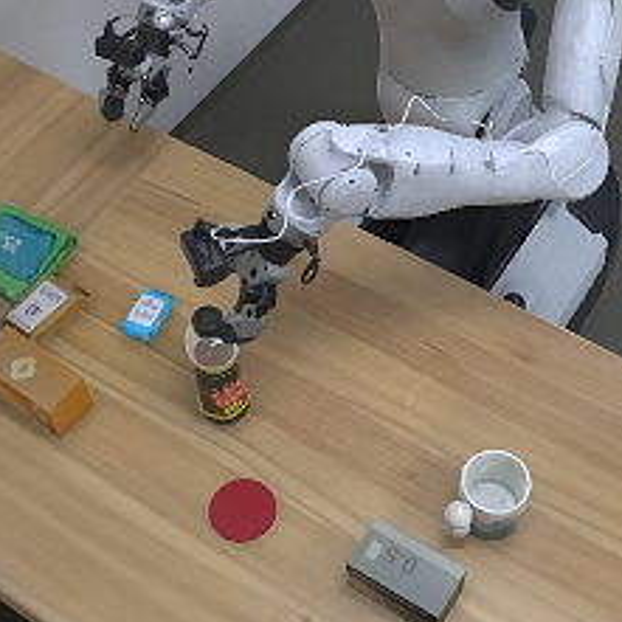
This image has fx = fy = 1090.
Which is at less depth: the teal sachet near column 23, row 251 or the black box near column 403, row 575? -> the black box
Please tell me the depth of the spot at column 446, row 237 as seen from the camera. -> 2.29 m
From this vantage point, how far off is the spot at column 361, row 201? -> 1.27 m
At what distance from the camera does the spot at column 505, row 173 appear? -> 1.33 m
I need the actual distance from the teal sachet near column 23, row 251 to the black box near column 403, row 575, not the on-screen one. -> 0.79 m
Any idea how far the spot at column 361, row 201 is from the spot at column 448, row 265? -> 1.05 m
Given the spot at column 516, row 291 and the spot at column 254, row 243, return the one farther from the camera. -> the spot at column 516, row 291
Please give distance of the spot at column 451, row 119 from the spot at column 446, row 237. -> 0.60 m
